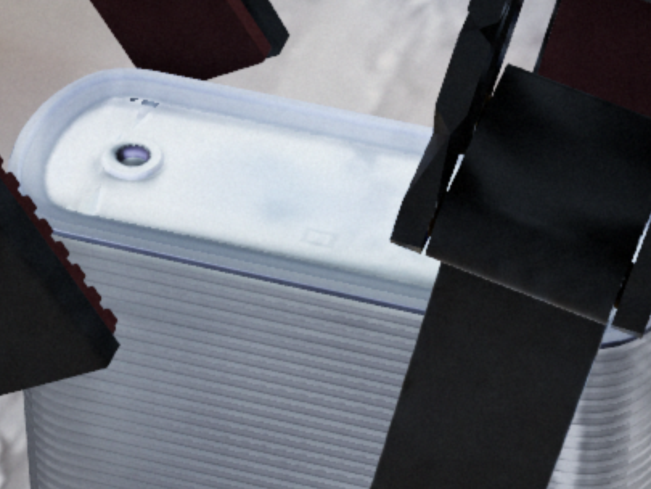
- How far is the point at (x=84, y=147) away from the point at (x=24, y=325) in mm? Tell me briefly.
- The straight-line distance between the point at (x=84, y=147) and the point at (x=24, y=325) is 42 mm.
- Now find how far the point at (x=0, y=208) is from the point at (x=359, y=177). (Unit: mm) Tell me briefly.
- The 3D distance between the point at (x=359, y=177) and the point at (x=0, y=208) comes to 61 mm.
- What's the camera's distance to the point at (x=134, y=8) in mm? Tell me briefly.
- Relative to the camera, the point at (x=134, y=8) sits at a depth of 559 mm.
